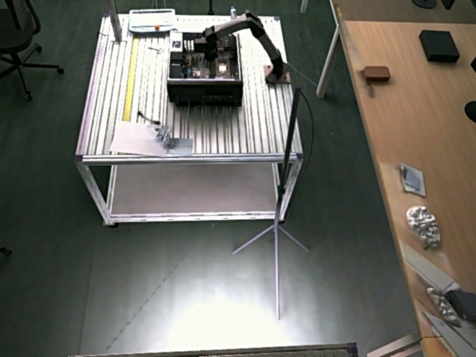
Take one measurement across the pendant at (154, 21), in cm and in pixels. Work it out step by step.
True size: about 29.9 cm
Endpoints: (128, 22), (175, 21)
Size in pixels = sqrt((175 - 128)^2 + (22 - 21)^2) = 47 px
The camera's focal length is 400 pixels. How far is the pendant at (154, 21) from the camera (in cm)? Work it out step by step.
Depth = focal length * true size / size in pixels = 400 * 29.9 / 47 = 254.5 cm
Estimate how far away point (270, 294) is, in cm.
256.3
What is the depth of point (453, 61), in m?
2.696
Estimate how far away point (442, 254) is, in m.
1.949
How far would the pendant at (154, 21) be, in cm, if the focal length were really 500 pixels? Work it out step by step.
Depth = focal length * true size / size in pixels = 500 * 29.9 / 47 = 318.1 cm
